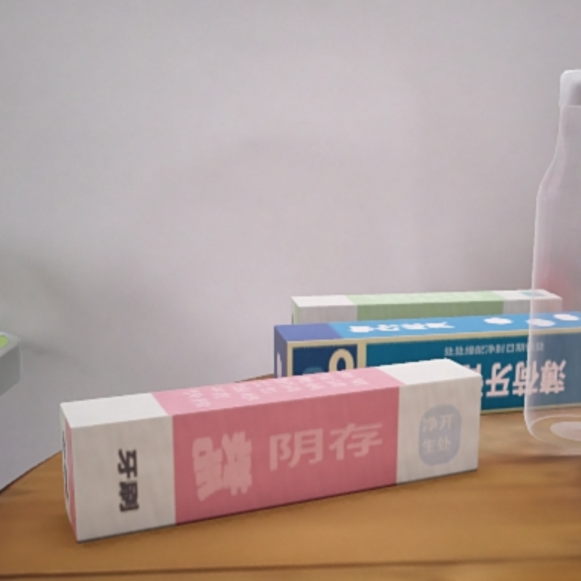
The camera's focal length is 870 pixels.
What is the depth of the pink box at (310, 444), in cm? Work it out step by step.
Real span ≈ 20.4 cm
Edges: (64, 473), (479, 425)
Apparent span = √((479 − 64)² + (473 − 425)²) = 418 px
Depth = focal length × real span / apparent span = 870 × 20.4 / 418 = 42.5 cm
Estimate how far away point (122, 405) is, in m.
0.386
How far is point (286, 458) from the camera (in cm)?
40.4
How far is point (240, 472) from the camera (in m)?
0.396
